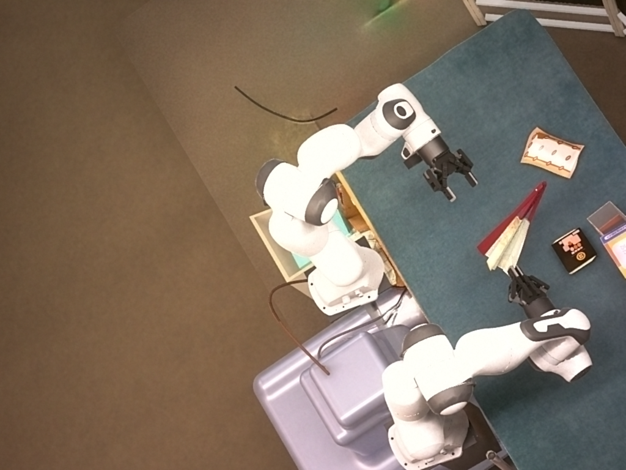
- What's the camera depth reading for the snack bag seen at (557,157)? Roughly is fine. Reply in plain English.
- The depth of the snack bag seen at (557,157) is 15 feet.
- In this picture, how far from the camera is the small black box seen at (570,253)? Roughly is fine. Reply in plain English.
- The small black box seen at (570,253) lies at roughly 14 feet from the camera.
- Give an estimate of the distance between the snack bag seen at (557,157) and the clear box seen at (602,220). Roughly is fine. Reply in plain English.
- distance from the snack bag seen at (557,157) to the clear box seen at (602,220) is roughly 1 foot
- If I'm looking through this camera, how far away is the folding hand fan seen at (499,251)? Roughly is fine. Reply in plain English.
- Along the camera's viewing axis, the folding hand fan seen at (499,251) is 14 feet out.
- In this picture, how far from the camera is the clear box seen at (602,220)? Roughly is fine. Reply in plain English.
- The camera sees the clear box seen at (602,220) at a depth of 14 feet.
- How far back from the lens is the surface at (605,381)? Roughly is fine. Reply in plain English.
- The surface at (605,381) sits 14 feet from the camera.
- How far is the surface at (340,321) from me, looking through this camera? Roughly is fine. Reply in plain English.
- Seen from the camera, the surface at (340,321) lies at a depth of 16 feet.
